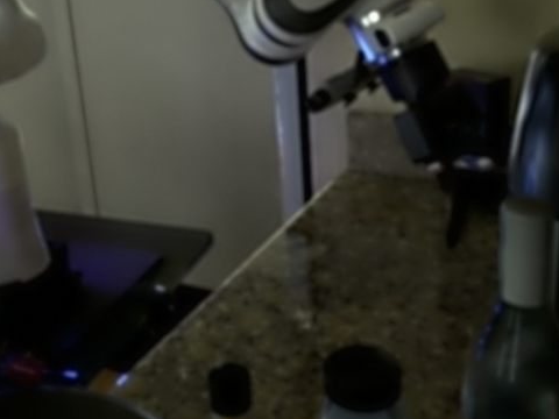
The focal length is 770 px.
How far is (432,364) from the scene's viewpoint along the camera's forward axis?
2.747ft

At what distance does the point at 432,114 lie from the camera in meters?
0.88

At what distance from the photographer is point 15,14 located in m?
1.01

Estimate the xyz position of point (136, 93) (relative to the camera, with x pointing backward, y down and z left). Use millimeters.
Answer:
(-2637, -401, 495)

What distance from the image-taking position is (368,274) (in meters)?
1.01

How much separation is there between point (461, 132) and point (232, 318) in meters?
0.35

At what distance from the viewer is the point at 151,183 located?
2.76 meters

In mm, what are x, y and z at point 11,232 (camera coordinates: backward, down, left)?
(-1097, 34, 387)

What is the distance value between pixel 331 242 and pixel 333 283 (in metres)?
0.11

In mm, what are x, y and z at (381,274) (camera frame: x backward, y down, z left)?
(-1014, 79, -127)

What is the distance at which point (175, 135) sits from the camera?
2634 mm

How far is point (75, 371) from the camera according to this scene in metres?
1.09

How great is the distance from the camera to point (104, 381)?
236.4cm

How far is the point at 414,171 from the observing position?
129.9 cm

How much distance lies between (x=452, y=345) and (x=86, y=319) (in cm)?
57.4

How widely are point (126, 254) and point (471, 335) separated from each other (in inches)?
27.21
